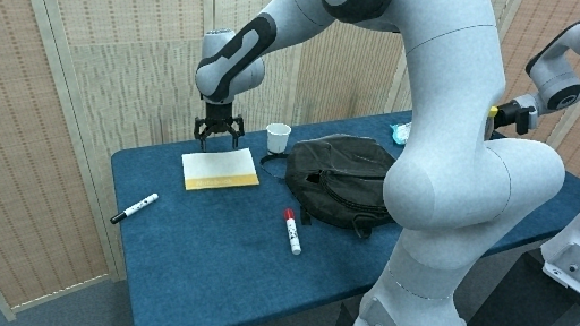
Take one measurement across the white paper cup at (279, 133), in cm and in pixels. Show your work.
Real size ≈ 9.9 cm
Endpoints: (279, 123), (279, 153)
Apparent size = 153 - 123 = 30 px
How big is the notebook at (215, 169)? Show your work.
Real size ≈ 21.0 cm
Endpoints: (183, 172), (253, 166)
Apparent size = sqrt((253 - 183)^2 + (172 - 166)^2) = 70 px
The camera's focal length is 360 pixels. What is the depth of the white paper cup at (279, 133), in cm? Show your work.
Distance = focal length * real size / apparent size = 360 * 9.9 / 30 = 118.8 cm
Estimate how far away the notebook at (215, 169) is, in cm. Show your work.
Distance = focal length * real size / apparent size = 360 * 21.0 / 70 = 108.0 cm
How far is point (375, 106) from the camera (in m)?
1.57
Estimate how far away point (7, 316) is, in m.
1.45
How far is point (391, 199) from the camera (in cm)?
47.4
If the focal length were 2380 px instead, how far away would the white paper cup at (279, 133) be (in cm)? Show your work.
Distance = focal length * real size / apparent size = 2380 * 9.9 / 30 = 785.4 cm
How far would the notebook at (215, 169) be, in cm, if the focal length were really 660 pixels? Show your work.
Distance = focal length * real size / apparent size = 660 * 21.0 / 70 = 198.0 cm
